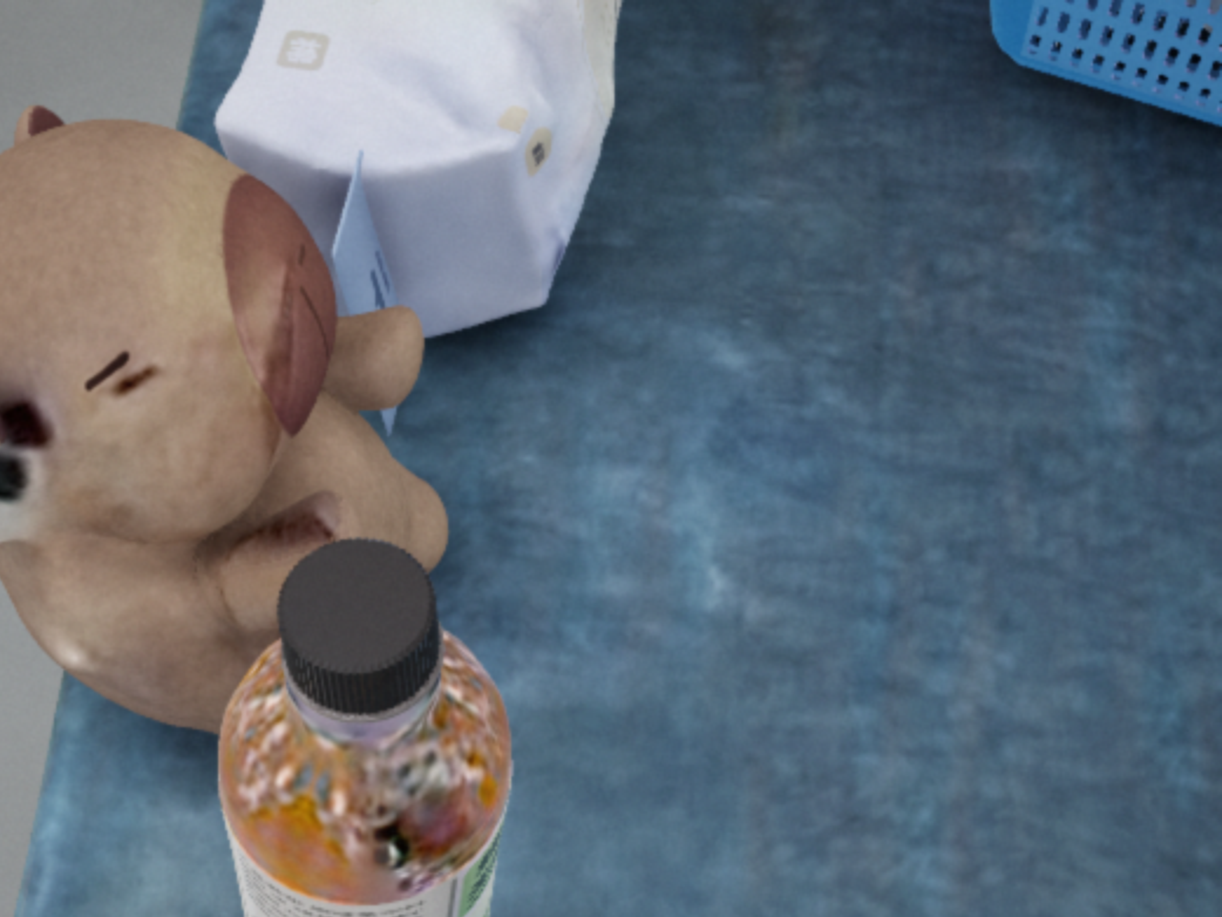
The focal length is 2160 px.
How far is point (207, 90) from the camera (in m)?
0.769
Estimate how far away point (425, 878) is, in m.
0.448
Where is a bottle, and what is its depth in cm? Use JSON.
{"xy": [378, 793], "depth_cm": 43.2}
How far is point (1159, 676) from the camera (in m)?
0.636
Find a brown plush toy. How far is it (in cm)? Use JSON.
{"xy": [193, 451], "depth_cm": 51.3}
